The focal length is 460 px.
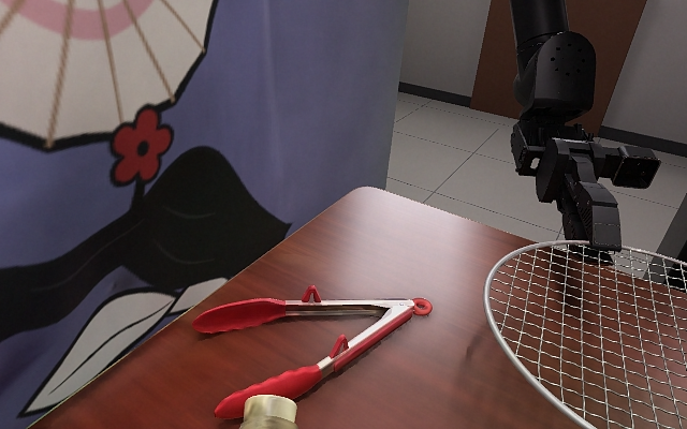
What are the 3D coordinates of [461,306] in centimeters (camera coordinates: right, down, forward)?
(13.3, 10.4, 51.6)

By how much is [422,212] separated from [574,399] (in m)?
0.330

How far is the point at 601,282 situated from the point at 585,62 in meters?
0.286

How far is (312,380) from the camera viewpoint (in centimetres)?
40.1

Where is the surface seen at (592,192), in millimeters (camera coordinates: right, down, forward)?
(262, -23, 481)

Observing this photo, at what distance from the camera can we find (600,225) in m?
0.455

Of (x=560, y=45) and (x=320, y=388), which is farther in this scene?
(x=560, y=45)

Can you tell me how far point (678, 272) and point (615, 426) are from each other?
394 millimetres

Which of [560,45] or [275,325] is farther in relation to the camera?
[560,45]

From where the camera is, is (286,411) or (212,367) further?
(212,367)

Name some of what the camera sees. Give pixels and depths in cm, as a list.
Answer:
- round wire grill [573,416]: 27.8 cm

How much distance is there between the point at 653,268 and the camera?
2.655 ft

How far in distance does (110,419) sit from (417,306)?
314 mm

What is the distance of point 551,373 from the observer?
0.442 meters

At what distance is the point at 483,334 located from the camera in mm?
482

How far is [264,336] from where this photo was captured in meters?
0.464

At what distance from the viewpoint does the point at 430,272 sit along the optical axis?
564 millimetres

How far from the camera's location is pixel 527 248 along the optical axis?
445mm
